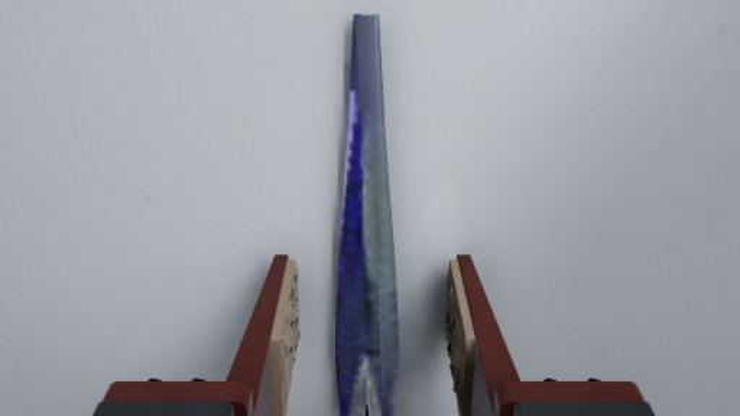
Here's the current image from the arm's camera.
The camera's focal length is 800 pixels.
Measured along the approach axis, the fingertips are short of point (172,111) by 0.7 centimeters.
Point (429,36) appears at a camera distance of 19.1 centimeters.
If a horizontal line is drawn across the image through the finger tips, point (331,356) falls below it.
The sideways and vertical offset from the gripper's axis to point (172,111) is 5.0 centimeters left and 4.8 centimeters up.
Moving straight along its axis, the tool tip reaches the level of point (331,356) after 0.6 centimeters.
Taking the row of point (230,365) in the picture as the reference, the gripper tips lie above it.
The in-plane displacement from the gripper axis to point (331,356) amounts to 1.1 centimeters left and 2.3 centimeters down.
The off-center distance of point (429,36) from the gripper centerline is 1.4 centimeters right.
